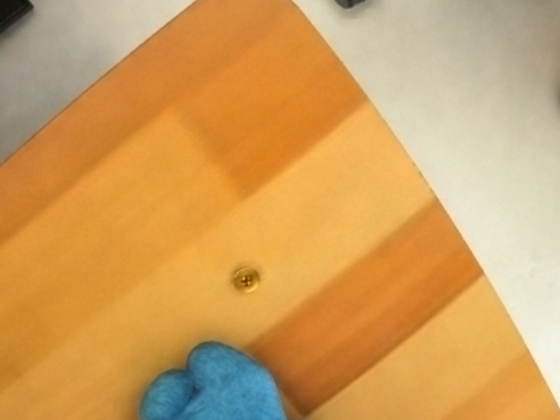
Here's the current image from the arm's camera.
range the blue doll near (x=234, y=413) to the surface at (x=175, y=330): 0.027 meters
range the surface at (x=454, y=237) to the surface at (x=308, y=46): 0.065 meters
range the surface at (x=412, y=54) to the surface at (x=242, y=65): 0.654 meters
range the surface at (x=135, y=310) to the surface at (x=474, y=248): 0.733 meters
